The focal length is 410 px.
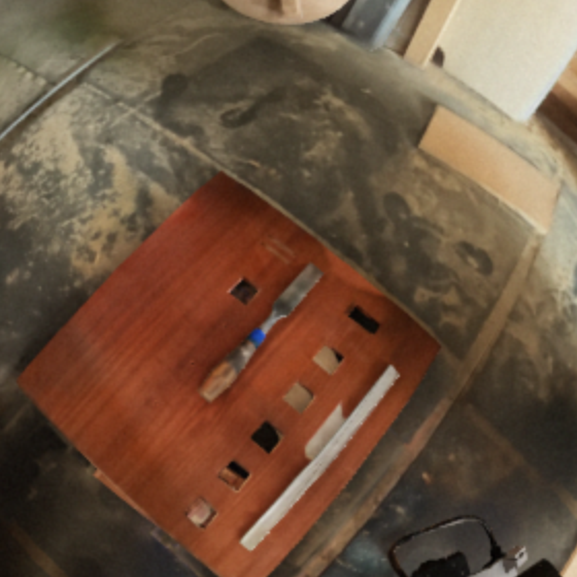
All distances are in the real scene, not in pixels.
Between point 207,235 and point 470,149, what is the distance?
60.2 cm

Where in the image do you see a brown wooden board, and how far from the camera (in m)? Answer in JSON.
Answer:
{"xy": [134, 380], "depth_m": 0.540}

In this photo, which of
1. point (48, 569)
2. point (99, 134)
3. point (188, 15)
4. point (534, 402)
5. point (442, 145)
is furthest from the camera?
point (188, 15)

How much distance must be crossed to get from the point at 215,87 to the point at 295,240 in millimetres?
408

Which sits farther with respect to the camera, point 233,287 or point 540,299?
point 540,299

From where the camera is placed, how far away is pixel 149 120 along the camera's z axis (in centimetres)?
73.7

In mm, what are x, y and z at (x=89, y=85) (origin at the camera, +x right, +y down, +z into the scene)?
(-419, -474, 763)

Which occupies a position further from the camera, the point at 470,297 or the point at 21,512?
the point at 470,297

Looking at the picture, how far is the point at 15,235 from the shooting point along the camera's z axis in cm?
61.9

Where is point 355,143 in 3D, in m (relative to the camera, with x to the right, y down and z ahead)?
(0.137, -0.290, 0.773)

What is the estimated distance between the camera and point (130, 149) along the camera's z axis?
0.707 metres

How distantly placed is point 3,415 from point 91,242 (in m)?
0.327

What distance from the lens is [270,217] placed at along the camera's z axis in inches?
25.93

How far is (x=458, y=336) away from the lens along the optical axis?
66.0 cm

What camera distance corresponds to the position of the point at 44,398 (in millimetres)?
510

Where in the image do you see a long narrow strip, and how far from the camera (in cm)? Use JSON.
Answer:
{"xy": [349, 425], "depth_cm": 55.3}

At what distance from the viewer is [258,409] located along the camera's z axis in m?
0.551

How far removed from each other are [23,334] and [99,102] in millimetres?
515

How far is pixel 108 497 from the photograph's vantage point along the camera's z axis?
49.6cm

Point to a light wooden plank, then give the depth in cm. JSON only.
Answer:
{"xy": [456, 155], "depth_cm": 79.2}
